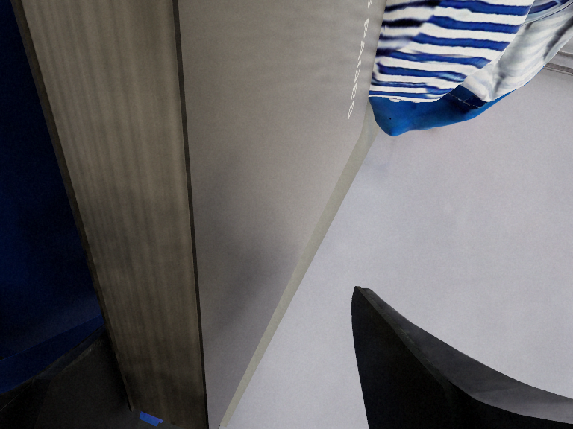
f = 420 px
Q1. Give me the range from the camera to pixel (226,414).
[1] 70.3 cm [2] 37.2 cm
A1. 2

Q2. Say how far pixel (284,73) is from pixel (54,258).
[1] 4.5 cm [2] 8.1 cm [3] 2.5 cm
A2. 2

Q3. Compute the depth of pixel (366,368) in camera coordinates.
[1] 12.6 cm [2] 8.3 cm [3] 19.1 cm
A3. 1

Q4. What distance separates pixel (54,258) from the camera?
[1] 21.8 cm [2] 41.5 cm [3] 11.5 cm [4] 6.0 cm
A4. 3

Q5. What is the depth separation between pixel (284,73) and pixel (307,358), the farther of the two?
[1] 38.9 cm [2] 57.6 cm [3] 17.7 cm [4] 26.3 cm
A5. 1

Q6. Distance from pixel (307,358) to pixel (276,278)?
[1] 37.4 cm [2] 78.0 cm
A6. 1

